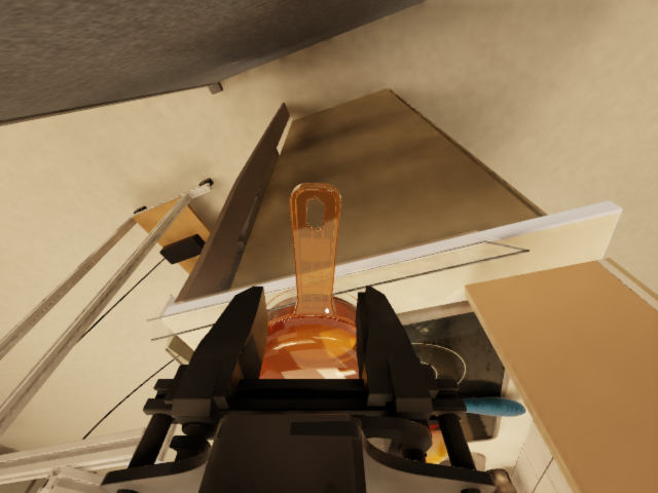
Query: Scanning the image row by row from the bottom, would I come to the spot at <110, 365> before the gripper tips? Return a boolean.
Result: True.
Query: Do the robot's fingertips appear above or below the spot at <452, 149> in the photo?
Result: Below.
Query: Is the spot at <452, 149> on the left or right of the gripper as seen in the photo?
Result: Right.
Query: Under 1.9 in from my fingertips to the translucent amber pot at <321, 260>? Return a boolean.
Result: True
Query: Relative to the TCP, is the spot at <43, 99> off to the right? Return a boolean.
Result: False
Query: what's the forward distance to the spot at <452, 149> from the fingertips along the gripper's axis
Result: ~9.8 in.
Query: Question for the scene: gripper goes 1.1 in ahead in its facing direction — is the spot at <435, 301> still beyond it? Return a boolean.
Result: True
